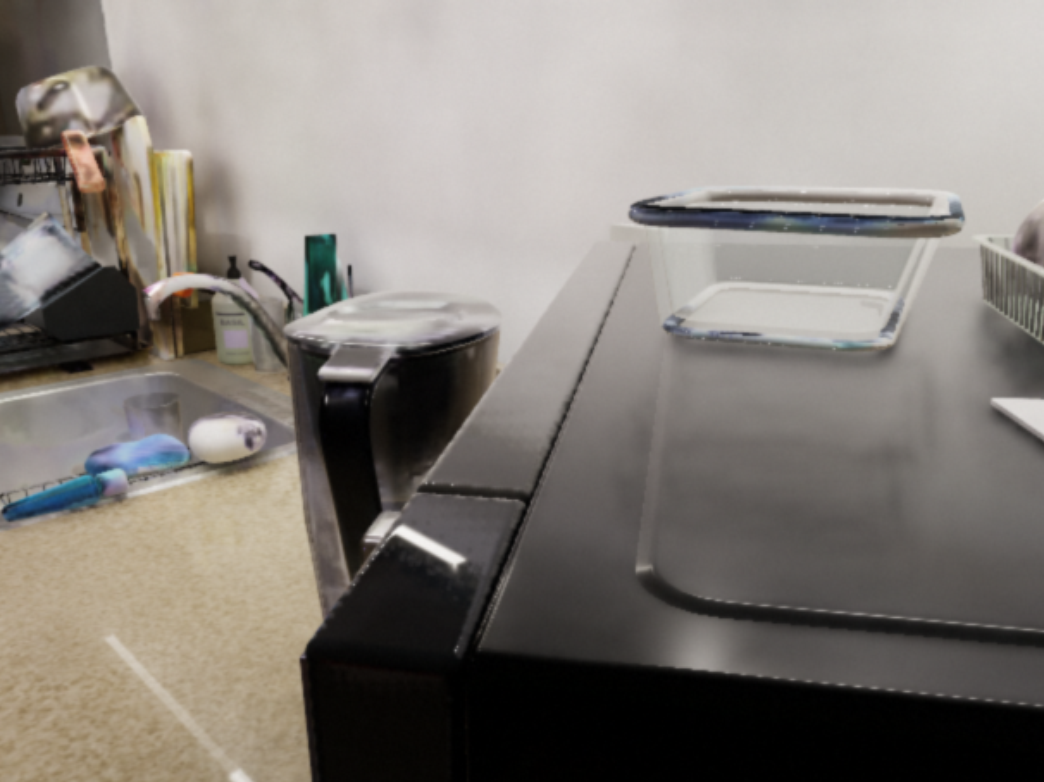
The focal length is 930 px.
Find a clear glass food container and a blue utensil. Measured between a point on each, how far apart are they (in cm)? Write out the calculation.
Clear glass food container: pixel (762, 243), depth ≈ 33.3 cm
Blue utensil: pixel (85, 484), depth ≈ 96.2 cm
Offset across the image ≈ 51.7 cm
Depth offset = 96.2 - 33.3 = 62.9 cm
Distance = sqrt(offset across the image^2 + depth offset^2) = sqrt(51.7^2 + 62.9^2) = 81.4 cm
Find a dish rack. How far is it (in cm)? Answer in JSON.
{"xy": [11, 360], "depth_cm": 153.9}
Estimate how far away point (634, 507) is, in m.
0.22
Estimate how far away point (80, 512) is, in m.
0.96
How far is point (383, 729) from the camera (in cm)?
17.1
